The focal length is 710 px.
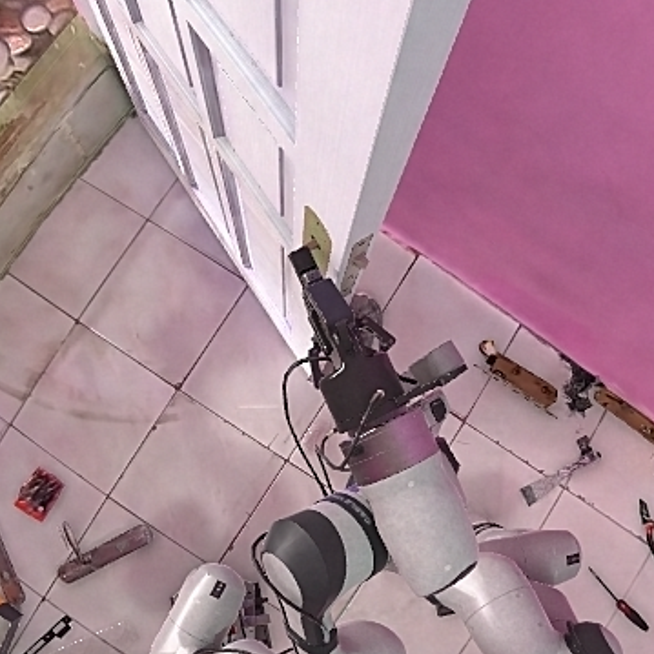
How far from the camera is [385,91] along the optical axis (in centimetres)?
34.8

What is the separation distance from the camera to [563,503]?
161.7 centimetres

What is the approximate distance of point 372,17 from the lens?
30.8 cm

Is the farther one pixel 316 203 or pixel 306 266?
pixel 306 266

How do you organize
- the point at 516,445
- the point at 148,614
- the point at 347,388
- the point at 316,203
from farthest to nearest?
the point at 516,445
the point at 148,614
the point at 347,388
the point at 316,203

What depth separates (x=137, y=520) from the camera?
155.7cm

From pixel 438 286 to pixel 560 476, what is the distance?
1.783ft

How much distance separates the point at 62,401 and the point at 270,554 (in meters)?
1.093

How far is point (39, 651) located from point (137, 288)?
3.012 ft

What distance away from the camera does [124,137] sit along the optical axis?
1.724 metres

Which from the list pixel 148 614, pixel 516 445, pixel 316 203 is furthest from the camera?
pixel 516 445

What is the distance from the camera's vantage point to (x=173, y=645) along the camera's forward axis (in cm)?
111.9

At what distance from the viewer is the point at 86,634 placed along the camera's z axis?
4.917 ft

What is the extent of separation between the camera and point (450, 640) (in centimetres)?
154.5

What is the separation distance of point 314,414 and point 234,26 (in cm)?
117.7

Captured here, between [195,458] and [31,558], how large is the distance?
18.70 inches

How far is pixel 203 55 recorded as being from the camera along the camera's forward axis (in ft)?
2.288

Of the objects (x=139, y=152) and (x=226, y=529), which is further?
(x=139, y=152)

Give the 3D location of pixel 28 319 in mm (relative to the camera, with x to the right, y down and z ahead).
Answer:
(-728, -24, 1627)

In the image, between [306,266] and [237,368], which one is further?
[237,368]

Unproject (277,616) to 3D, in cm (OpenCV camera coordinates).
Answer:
(-11.0, 66.5, 153.5)

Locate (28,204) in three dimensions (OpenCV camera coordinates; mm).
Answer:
(-710, -299, 1577)

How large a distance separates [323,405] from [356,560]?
3.155 feet
